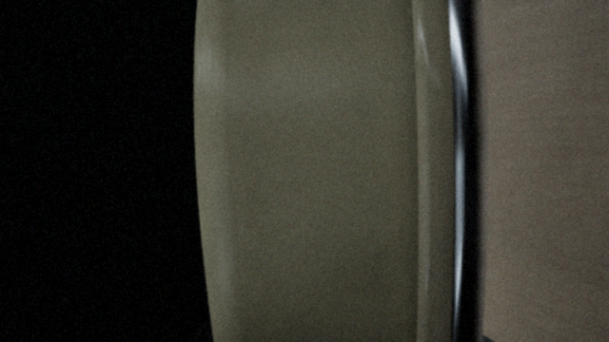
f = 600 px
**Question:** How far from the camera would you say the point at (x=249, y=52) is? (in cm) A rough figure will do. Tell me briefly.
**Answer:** The point at (x=249, y=52) lies at roughly 6 cm from the camera.

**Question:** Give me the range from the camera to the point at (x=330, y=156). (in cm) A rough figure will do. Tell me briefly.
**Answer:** Relative to the camera, the point at (x=330, y=156) sits at a depth of 6 cm.

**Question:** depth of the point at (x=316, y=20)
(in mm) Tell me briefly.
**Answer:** From the viewpoint of this photo, the point at (x=316, y=20) is 60 mm away.

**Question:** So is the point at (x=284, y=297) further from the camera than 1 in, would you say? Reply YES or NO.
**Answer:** YES.

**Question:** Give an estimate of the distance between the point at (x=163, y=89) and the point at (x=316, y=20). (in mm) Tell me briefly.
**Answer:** From the point at (x=163, y=89) to the point at (x=316, y=20) it is 1421 mm.

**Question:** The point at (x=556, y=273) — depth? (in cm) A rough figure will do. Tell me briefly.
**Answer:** The estimated depth of the point at (x=556, y=273) from the camera is 34 cm.

